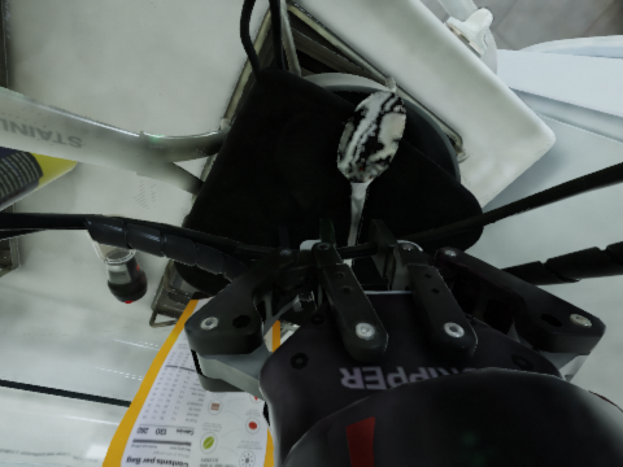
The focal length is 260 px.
What's the camera's distance to the grate located at [190, 295]? (in inches) A rough figure will do. Just the number.
14
For the spot at pixel [275, 365] and the silver spoon located at [378, 148], which is farther from the camera?
silver spoon located at [378, 148]
Give the 3D distance separating the grate located at [190, 295] and the silver spoon located at [378, 148]. (in inches) A rough figure will do. Just the number.
12
What depth would a depth sensor at the camera report for the spot at pixel [65, 118]? (in inches) A rough figure will do. Just the number.
5
Which is the more distant of the spot at pixel [609, 75] and the spot at pixel [387, 9]?
spot at pixel [609, 75]
Give me the depth of the spot at pixel [609, 319]. (in inches) A rough figure will do. Just the number.
8
